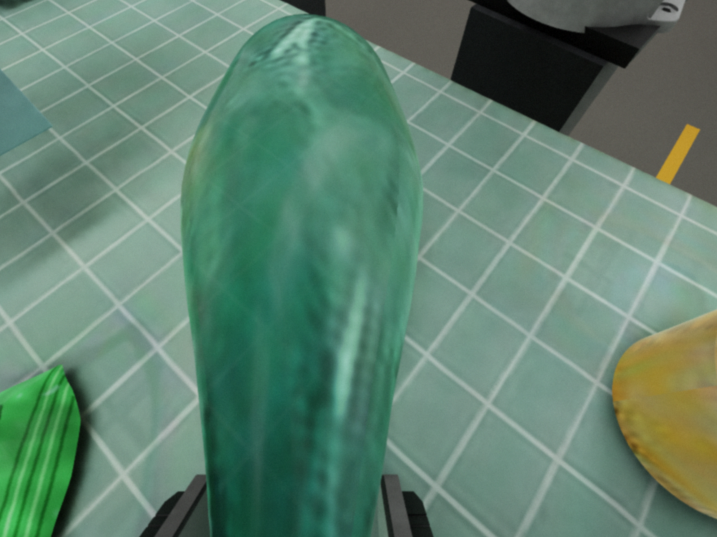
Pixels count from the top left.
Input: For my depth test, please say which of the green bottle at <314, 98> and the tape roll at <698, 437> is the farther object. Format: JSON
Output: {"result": "tape roll"}
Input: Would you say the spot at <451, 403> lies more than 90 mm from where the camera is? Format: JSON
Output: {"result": true}
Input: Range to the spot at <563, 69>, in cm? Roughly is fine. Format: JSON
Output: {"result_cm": 34}
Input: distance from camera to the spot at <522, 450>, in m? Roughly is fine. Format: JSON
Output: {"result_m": 0.17}
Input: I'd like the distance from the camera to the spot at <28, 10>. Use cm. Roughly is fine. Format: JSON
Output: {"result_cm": 33}
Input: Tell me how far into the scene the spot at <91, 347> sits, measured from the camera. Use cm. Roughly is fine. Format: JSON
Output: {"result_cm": 19}
